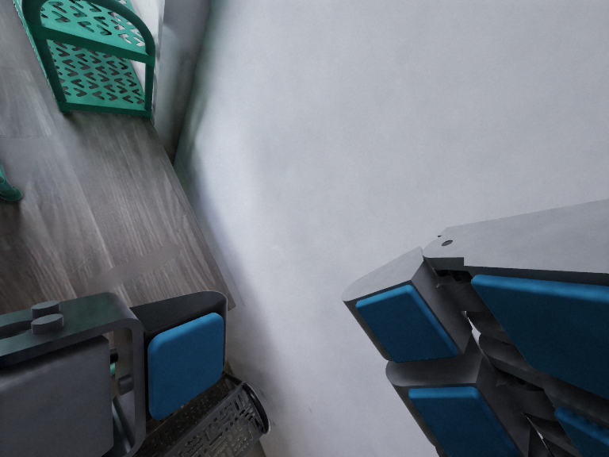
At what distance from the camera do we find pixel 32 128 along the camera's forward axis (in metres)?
0.498

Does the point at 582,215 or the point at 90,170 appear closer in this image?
the point at 582,215

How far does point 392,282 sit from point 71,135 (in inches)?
33.29

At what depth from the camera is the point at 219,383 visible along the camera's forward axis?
0.936 m

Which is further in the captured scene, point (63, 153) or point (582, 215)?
point (63, 153)

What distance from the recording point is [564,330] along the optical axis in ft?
0.103

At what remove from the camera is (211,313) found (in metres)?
0.060

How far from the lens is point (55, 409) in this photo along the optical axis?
37mm

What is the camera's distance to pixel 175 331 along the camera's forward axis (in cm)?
5.1

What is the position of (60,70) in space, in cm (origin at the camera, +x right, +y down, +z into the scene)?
(-65.1, -42.2, 54.1)

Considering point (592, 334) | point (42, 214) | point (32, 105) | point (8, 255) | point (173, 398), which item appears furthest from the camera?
point (32, 105)

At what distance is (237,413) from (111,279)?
672 mm

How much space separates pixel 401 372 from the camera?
68mm

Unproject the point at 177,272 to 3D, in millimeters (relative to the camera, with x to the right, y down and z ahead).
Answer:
(-363, 126, 579)

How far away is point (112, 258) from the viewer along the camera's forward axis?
50.6 centimetres

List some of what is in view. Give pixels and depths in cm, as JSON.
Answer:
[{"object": "grey shoe rack", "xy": [196, 428], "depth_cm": 68.5}]

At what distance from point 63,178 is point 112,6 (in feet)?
1.300

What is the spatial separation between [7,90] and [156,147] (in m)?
0.302
